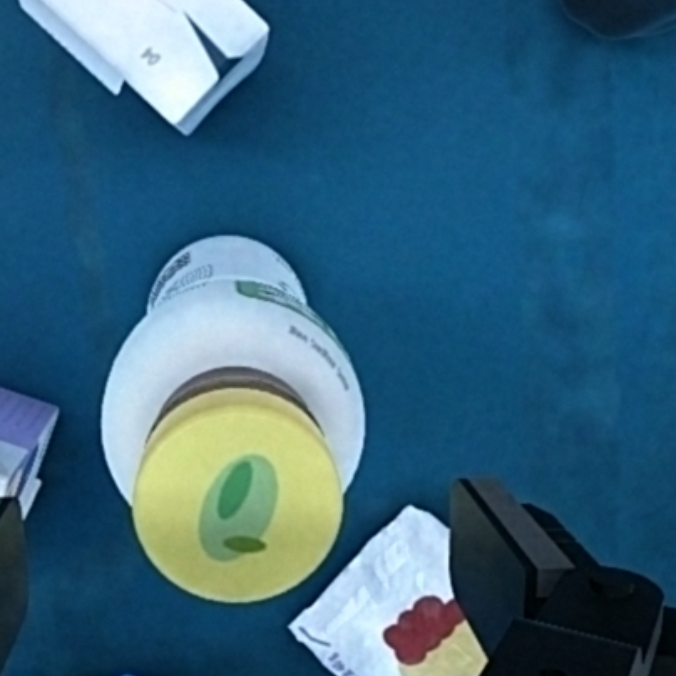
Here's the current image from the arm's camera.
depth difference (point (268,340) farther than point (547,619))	96 mm.
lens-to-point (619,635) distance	99 mm.
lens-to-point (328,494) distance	165 mm.
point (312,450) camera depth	162 mm.
